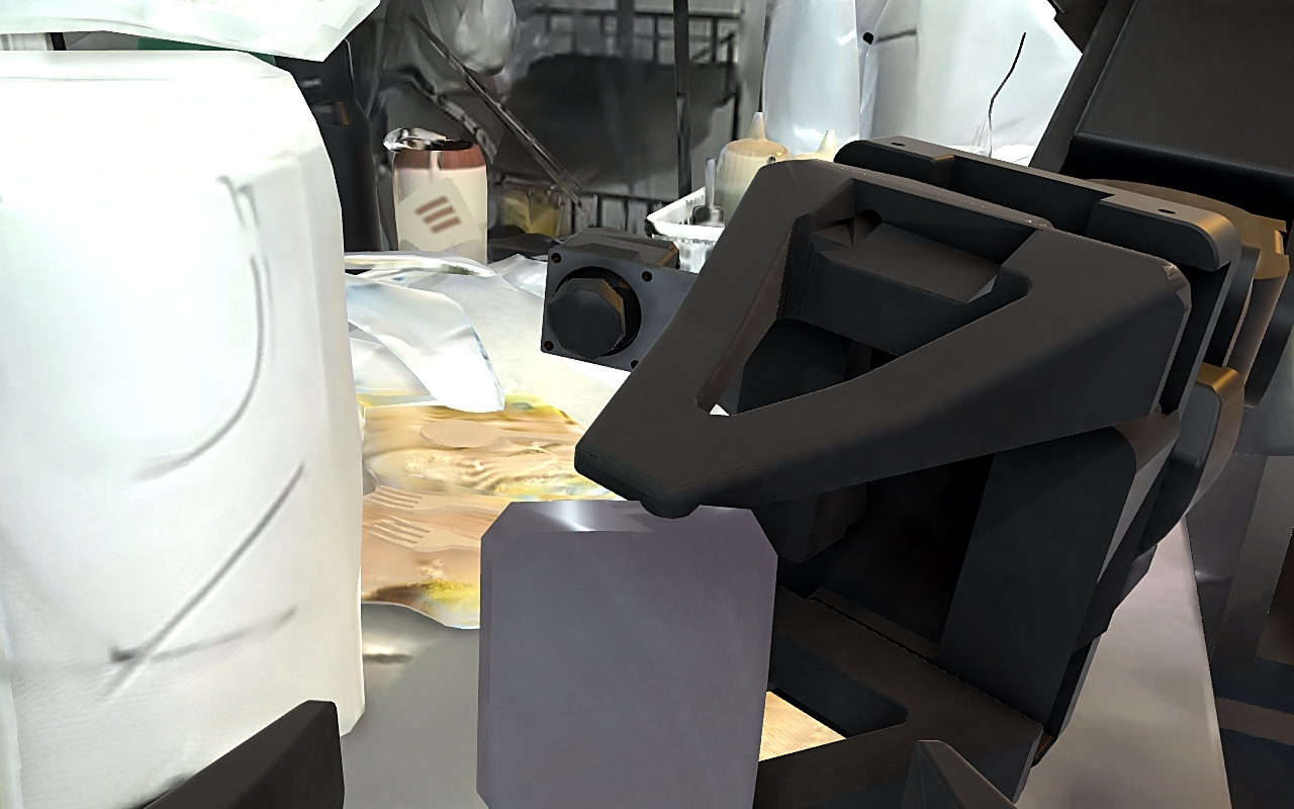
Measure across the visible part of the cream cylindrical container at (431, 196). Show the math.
Actual size ≈ 7.2 cm
Edge pixels: (393, 196), (487, 196)
Apparent size = 487 − 393 = 94 px
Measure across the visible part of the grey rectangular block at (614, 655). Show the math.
Actual size ≈ 3.2 cm
Edge pixels: (479, 653), (769, 658)
Apparent size = √((769 − 479)² + (658 − 653)²) = 290 px
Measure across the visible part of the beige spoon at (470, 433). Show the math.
Actual size ≈ 7.8 cm
Edge pixels: (419, 433), (555, 433)
Apparent size = 555 − 419 = 136 px
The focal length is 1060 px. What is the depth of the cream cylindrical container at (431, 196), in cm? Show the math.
Distance = focal length × actual size / apparent size = 1060 × 7.2 / 94 = 81.2 cm
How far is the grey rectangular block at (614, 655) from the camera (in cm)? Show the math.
Distance = focal length × actual size / apparent size = 1060 × 3.2 / 290 = 11.7 cm
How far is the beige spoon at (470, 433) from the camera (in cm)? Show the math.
Distance = focal length × actual size / apparent size = 1060 × 7.8 / 136 = 60.8 cm
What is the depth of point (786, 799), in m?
0.14
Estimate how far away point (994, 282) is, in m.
0.14
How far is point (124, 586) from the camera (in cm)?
32.2
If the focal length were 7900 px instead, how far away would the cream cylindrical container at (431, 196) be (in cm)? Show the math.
Distance = focal length × actual size / apparent size = 7900 × 7.2 / 94 = 605.1 cm
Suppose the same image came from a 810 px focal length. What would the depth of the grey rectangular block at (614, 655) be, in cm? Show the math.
Distance = focal length × actual size / apparent size = 810 × 3.2 / 290 = 8.9 cm
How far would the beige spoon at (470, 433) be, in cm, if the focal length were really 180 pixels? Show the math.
Distance = focal length × actual size / apparent size = 180 × 7.8 / 136 = 10.3 cm
